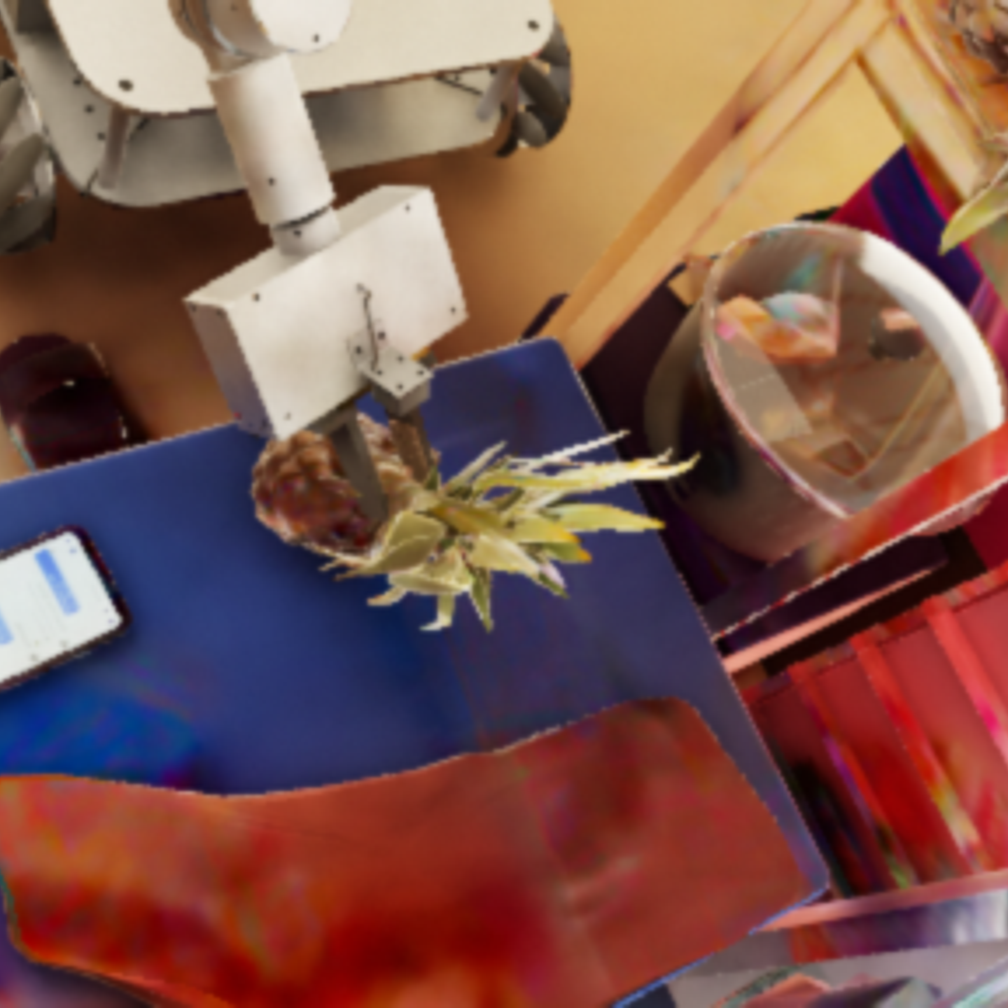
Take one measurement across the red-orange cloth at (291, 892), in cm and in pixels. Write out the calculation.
Physical size ≈ 49.5 cm
Edge pixels: (7, 928), (780, 832)
Size in pixels = √((780 - 7)² + (928 - 832)²) = 779 px
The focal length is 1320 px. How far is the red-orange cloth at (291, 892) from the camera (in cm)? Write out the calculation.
Distance from the camera = focal length × physical size / size in pixels = 1320 × 49.5 / 779 = 83.9 cm
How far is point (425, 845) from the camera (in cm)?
81.9
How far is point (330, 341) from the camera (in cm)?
72.9
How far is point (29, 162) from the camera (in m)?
1.198
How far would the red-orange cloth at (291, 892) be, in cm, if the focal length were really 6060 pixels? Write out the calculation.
Distance from the camera = focal length × physical size / size in pixels = 6060 × 49.5 / 779 = 385.1 cm
